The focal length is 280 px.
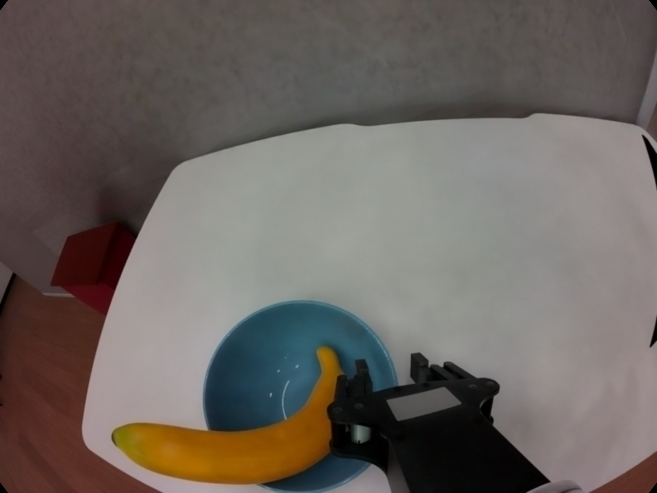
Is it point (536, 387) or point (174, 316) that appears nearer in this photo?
point (536, 387)

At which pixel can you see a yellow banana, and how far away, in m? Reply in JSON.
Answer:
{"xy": [166, 452], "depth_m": 0.113}

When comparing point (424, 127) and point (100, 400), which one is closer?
point (100, 400)

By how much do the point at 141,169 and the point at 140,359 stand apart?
50.0cm

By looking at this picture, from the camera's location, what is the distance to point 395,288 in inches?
11.15

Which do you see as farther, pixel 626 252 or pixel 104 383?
pixel 104 383

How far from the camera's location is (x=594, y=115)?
0.375 m

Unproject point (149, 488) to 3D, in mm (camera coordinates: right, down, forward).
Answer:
(-796, 1072, 715)

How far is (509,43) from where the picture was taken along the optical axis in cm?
32.3

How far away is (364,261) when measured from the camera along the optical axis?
0.311m

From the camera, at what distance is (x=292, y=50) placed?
0.385 metres

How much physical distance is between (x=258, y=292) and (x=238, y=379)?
0.117 meters

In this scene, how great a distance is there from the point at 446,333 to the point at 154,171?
0.699 meters

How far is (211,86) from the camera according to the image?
0.431 m

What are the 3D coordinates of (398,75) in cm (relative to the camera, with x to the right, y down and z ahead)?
(12.1, -29.8, 41.3)

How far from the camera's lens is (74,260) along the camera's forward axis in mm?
683

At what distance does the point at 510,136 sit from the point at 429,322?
365 millimetres

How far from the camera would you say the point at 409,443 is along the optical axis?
0.272ft
